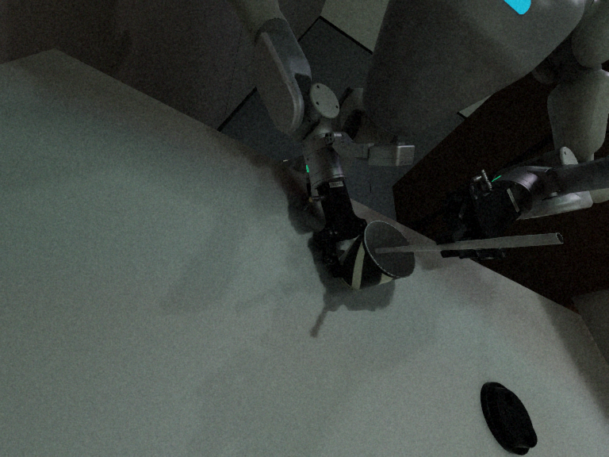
the spot at pixel <514, 398> depth (from camera):
37.3 centimetres
farther target (the long thin white tube @ <475, 245>, the spot at pixel <5, 147>):
The spot at pixel <5, 147>
the spot at pixel <266, 156> range from camera:
45.2 centimetres
distance between the spot at pixel <5, 147> and the long thin white tube @ <475, 245>:
51.1 centimetres
camera range to the spot at pixel <231, 309>:
27.9 centimetres
